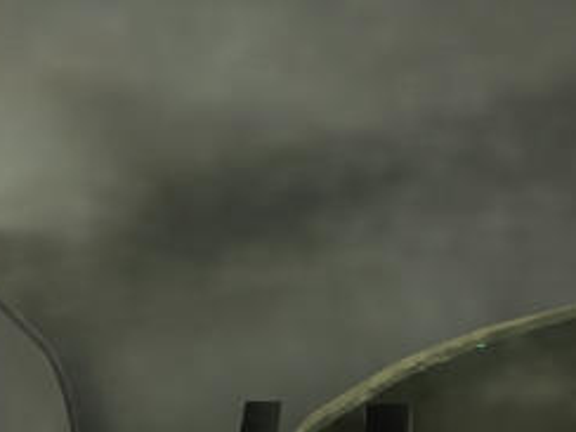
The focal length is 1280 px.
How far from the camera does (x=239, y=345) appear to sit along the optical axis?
0.935ft

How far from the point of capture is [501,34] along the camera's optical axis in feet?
0.82

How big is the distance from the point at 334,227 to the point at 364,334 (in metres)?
0.03

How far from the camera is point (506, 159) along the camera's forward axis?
287mm

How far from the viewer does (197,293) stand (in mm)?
290

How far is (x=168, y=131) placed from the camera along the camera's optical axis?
10.29 inches

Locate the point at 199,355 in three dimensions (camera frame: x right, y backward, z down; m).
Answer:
(-0.019, -0.285, 0.031)

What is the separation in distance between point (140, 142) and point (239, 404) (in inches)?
2.43

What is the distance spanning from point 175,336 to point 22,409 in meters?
0.06

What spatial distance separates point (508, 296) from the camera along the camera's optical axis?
0.925 feet

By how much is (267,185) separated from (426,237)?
0.124 feet

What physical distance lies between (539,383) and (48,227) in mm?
124

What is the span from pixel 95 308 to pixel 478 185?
9.1 cm

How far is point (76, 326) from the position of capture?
0.953 feet

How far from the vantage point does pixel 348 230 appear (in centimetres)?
29.0

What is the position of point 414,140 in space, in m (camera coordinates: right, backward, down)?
(0.028, -0.283, -0.017)

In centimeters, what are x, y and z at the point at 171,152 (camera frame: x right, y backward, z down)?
(-2.4, -27.0, -1.3)

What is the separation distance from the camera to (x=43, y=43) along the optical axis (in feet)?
0.74

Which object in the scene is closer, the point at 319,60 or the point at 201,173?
the point at 319,60
